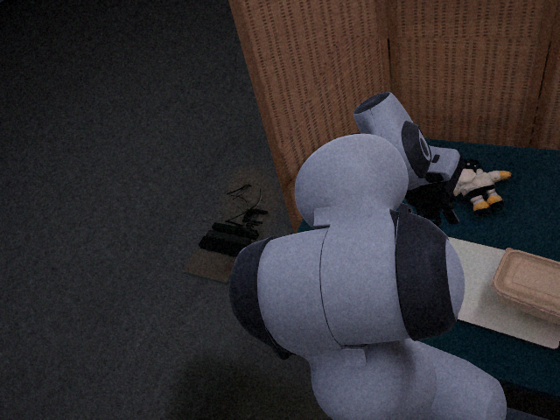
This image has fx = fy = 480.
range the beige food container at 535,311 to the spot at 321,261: 31 inches
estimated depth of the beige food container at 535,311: 39 inches
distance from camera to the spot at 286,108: 72 inches
